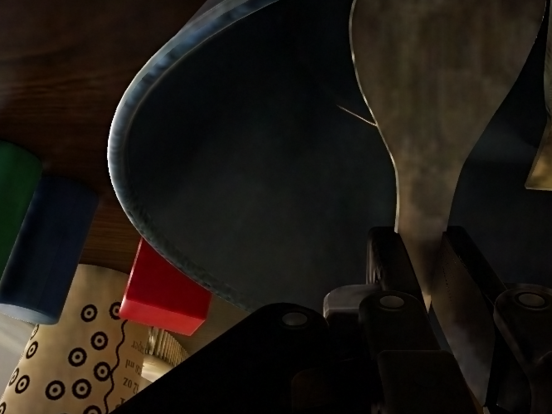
Taking depth into account, what's the distance between the point at (305, 320) and the point at (437, 293)?
(A) 10.4 cm
(B) 3.3 cm
(C) 1.9 cm
(D) 5.9 cm
(D) 5.9 cm
What's the camera depth reading for the point at (16, 256)?
(A) 57.0 cm
(B) 242.0 cm
(C) 27.7 cm
(D) 117.5 cm
(C) 27.7 cm
Estimate the camera's range to the point at (305, 320).
(A) 18.5 cm
(B) 7.2 cm
(C) 11.5 cm
(C) 11.5 cm
Is the point at (437, 293) in front of the point at (525, 129), as seen from the camera?
(A) Yes
(B) No
(A) Yes
how about the point at (204, 280), is it farther than 7 cm from the camera
(A) Yes
(B) No
(A) Yes
How far into the scene is the point at (544, 119), counting from the camera?
(A) 72.3 cm
(B) 37.2 cm
(C) 19.1 cm
(C) 19.1 cm
depth of the point at (27, 12)
(A) 19.5 cm
(B) 30.0 cm
(A) 19.5 cm
